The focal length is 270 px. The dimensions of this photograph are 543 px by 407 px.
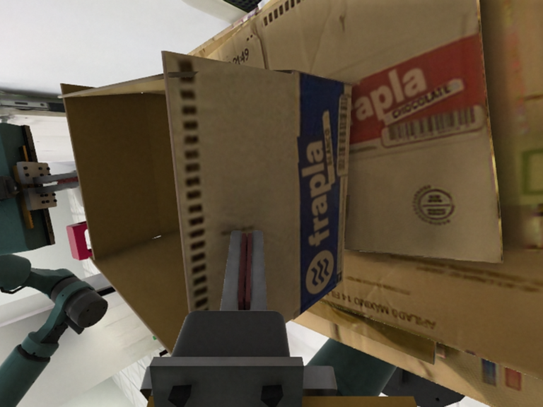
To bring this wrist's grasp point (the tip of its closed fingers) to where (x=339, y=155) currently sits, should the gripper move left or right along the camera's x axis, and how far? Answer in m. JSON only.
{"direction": "right", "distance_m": 0.072}

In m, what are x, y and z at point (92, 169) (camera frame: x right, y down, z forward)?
(-0.194, -0.037, 0.286)

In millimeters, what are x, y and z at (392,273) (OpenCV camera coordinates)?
(125, 73, 293)

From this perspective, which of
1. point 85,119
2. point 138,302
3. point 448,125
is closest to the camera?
point 448,125

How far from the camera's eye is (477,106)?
0.20 m

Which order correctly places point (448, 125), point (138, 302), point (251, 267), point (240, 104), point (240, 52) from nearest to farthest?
point (251, 267) → point (240, 104) → point (448, 125) → point (138, 302) → point (240, 52)

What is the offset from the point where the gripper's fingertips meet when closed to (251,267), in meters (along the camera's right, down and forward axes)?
(0.004, 0.008, -0.023)

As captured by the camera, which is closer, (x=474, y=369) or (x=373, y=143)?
(x=373, y=143)

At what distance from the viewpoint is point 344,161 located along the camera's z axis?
9.91 inches

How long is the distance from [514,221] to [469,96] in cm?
10.0

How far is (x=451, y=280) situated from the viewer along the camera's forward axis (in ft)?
0.84

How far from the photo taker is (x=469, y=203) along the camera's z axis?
0.711 ft

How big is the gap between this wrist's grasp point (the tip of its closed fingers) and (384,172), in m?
0.17

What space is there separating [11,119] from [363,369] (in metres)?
1.22

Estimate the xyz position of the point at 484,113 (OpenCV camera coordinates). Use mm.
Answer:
(147, -63, 199)

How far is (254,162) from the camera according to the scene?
0.17m

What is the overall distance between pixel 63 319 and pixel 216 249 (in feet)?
1.79

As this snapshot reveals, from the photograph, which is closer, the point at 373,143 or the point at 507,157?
the point at 507,157

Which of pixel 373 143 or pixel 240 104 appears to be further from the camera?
pixel 373 143

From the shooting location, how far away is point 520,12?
0.19 meters

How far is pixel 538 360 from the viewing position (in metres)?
0.23

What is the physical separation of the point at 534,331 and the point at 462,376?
114mm

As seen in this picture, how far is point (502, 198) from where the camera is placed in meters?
0.22

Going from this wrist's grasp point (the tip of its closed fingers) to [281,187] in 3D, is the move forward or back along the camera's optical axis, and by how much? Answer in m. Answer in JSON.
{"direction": "forward", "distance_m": 0.046}

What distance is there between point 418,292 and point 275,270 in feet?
0.55

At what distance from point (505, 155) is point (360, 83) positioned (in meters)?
0.12

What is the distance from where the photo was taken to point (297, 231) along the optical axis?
0.21 m
